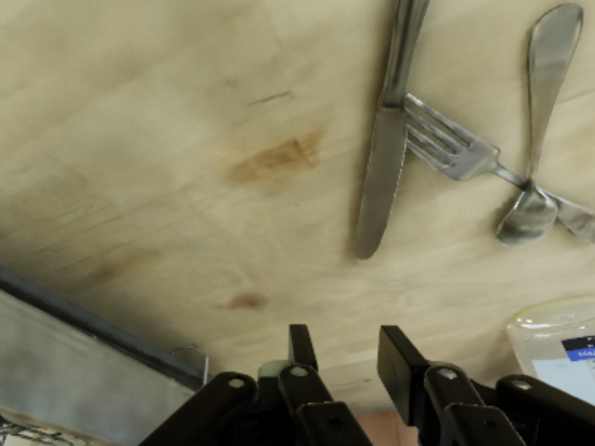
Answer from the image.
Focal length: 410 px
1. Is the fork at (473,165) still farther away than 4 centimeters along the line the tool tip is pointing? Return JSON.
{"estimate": true}
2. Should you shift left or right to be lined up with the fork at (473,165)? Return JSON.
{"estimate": "right"}
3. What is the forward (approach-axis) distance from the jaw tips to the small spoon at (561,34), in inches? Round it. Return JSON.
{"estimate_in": 2}
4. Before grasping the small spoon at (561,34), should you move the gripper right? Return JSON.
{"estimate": true}
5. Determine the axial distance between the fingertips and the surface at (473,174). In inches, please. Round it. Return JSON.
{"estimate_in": 4}
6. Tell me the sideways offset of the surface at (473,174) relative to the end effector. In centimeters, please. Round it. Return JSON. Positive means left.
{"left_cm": -9}
